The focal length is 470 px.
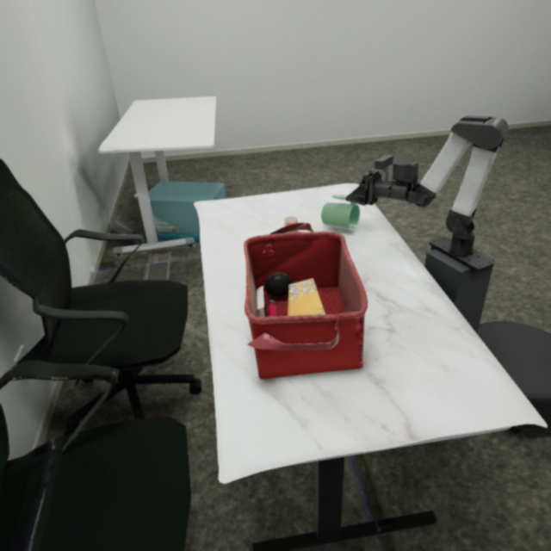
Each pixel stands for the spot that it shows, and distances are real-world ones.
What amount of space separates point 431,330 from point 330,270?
0.31 metres

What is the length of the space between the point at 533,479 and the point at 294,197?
1.31 meters

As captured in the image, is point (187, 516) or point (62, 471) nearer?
point (187, 516)

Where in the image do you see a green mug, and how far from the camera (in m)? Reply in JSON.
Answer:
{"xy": [343, 213], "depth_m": 1.564}

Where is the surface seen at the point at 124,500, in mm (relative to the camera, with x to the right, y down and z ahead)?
(-361, 538, 1131)

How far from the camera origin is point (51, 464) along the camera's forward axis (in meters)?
1.23

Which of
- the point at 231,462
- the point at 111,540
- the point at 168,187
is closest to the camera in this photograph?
the point at 231,462

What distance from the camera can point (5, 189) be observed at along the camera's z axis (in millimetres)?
1578

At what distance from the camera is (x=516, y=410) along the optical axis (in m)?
0.94

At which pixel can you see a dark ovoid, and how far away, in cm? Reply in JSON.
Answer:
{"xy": [281, 280], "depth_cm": 125.8}

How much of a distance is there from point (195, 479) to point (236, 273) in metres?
0.77

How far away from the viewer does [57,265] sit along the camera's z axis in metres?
1.68

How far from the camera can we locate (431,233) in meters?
3.09

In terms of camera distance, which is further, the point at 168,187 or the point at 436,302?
the point at 168,187

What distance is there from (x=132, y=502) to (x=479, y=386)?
2.752 ft

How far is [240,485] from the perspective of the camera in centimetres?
162.5

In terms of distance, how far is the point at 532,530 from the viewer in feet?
4.77

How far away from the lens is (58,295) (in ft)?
5.57

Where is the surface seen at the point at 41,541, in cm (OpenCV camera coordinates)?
(-52.2, 59.3, 105.7)
